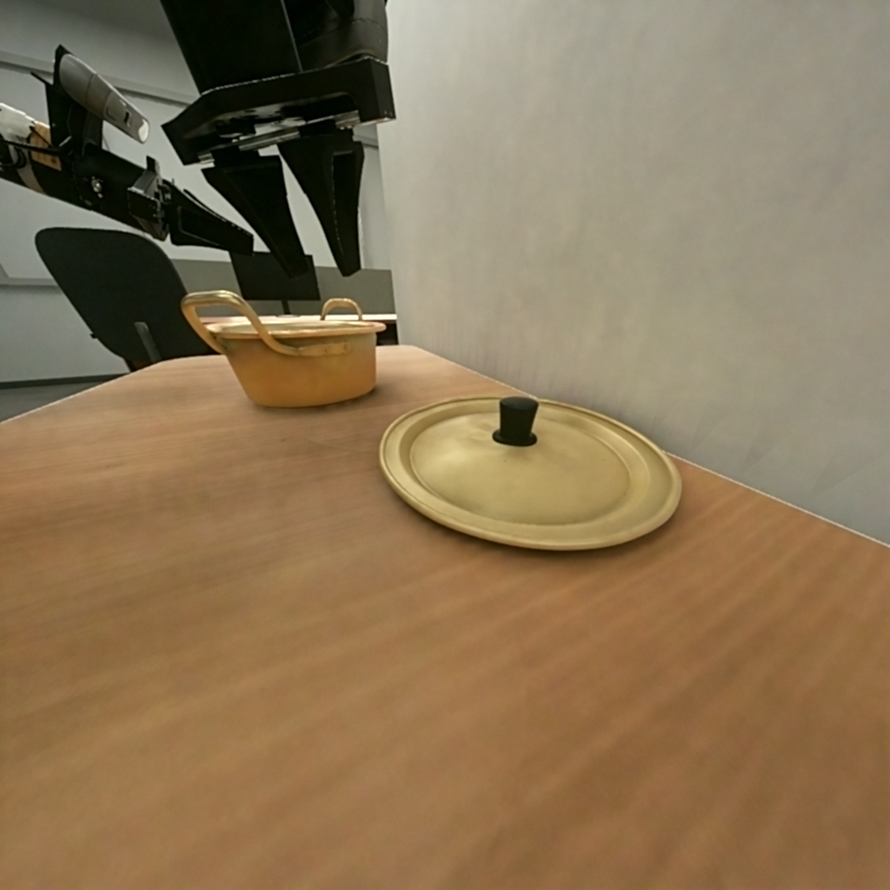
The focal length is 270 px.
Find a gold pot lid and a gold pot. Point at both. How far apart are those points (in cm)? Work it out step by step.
Gold pot lid: at (457, 477), depth ≈ 13.9 cm
Gold pot: at (264, 358), depth ≈ 21.5 cm
Difference in the image plane ≈ 17.5 cm
Depth difference = 21.5 − 13.9 = 7.6 cm
Straight-line distance = √(difference in the image plane² + depth difference²) = √(17.5² + 7.6²) = 19.1 cm
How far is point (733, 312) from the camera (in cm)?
13.7
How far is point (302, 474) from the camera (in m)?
0.152
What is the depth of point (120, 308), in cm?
127.7
